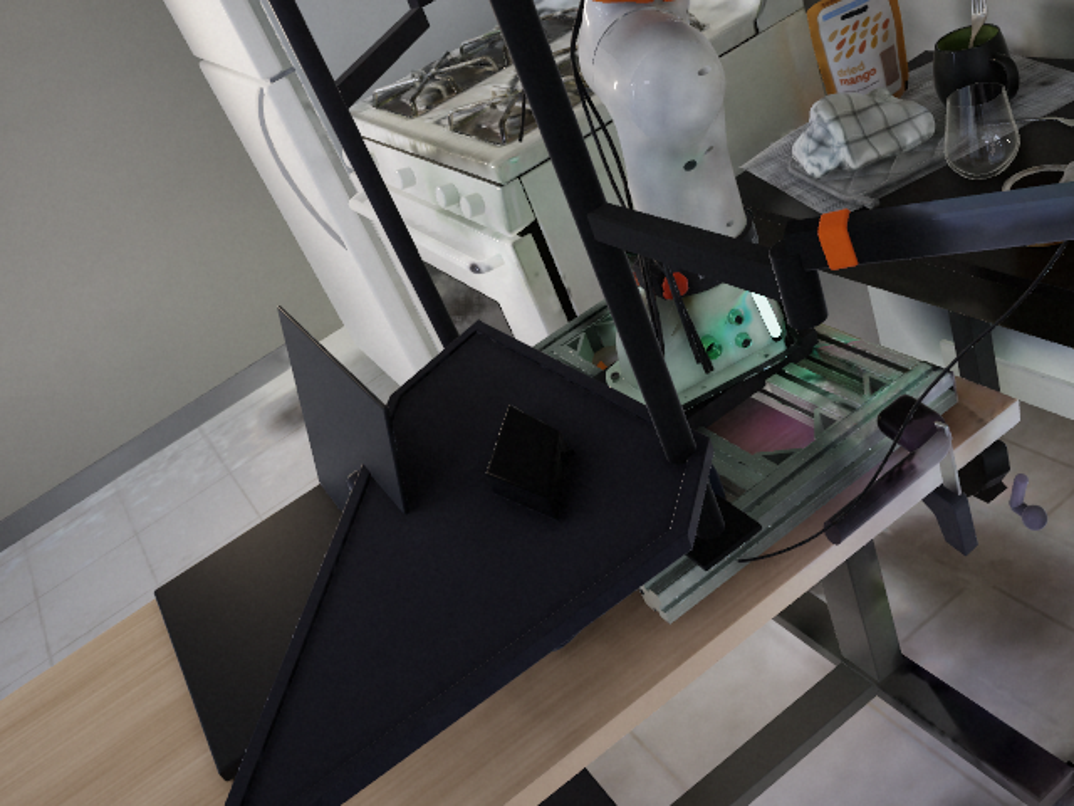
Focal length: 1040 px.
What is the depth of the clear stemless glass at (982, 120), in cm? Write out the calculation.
Real size: about 12.5 cm
Edge pixels: (982, 82), (982, 179)
Size in pixels = 179 - 82 = 97 px
Distance from the camera = focal length * real size / size in pixels = 1040 * 12.5 / 97 = 134.0 cm
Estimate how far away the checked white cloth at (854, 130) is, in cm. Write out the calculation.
Real size: about 19.2 cm
Edge pixels: (797, 140), (932, 118)
Size in pixels = sqrt((932 - 797)^2 + (140 - 118)^2) = 137 px
Distance from the camera = focal length * real size / size in pixels = 1040 * 19.2 / 137 = 145.8 cm
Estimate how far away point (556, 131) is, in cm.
75.3
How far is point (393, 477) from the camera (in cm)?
100.5
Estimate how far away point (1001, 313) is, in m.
1.25
